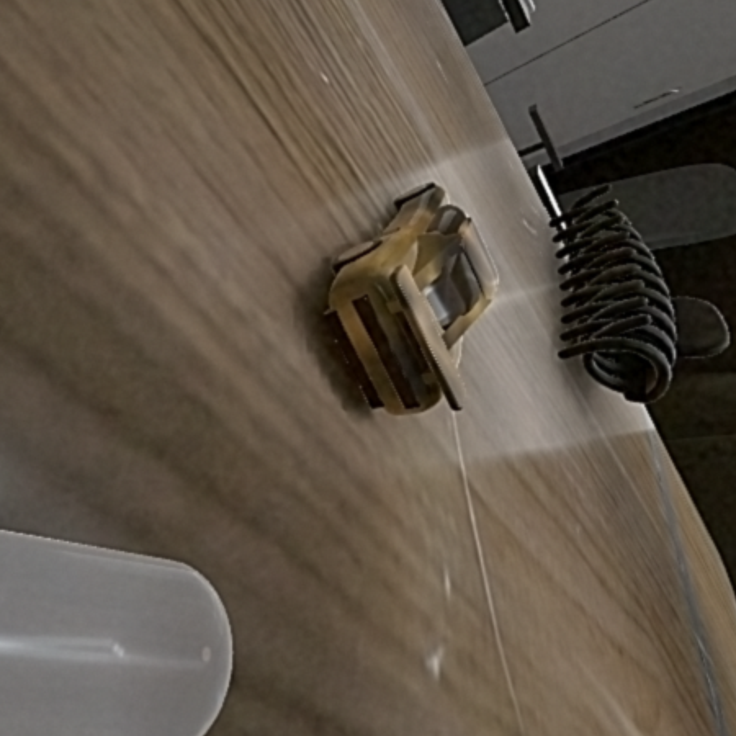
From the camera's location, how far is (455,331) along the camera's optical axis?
0.287 ft

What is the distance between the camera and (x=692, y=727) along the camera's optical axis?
0.24m

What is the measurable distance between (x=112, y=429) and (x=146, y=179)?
2.9cm

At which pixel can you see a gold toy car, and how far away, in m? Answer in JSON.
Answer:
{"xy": [396, 275], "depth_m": 0.070}

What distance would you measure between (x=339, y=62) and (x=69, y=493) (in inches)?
4.21

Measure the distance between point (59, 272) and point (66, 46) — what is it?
27 mm

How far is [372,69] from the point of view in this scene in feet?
0.41

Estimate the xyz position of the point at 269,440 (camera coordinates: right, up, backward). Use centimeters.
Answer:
(-1.4, -0.8, -6.3)

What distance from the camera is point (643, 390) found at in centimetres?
22.4

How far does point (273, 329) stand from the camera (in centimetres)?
6.8

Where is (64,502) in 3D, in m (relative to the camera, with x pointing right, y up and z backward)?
(-0.026, -0.011, -0.038)

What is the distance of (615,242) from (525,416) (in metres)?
0.13

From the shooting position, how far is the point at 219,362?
0.189 ft

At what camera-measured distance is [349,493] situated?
0.252 feet

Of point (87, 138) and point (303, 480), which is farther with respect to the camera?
point (303, 480)

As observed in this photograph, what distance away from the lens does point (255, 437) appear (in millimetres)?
61
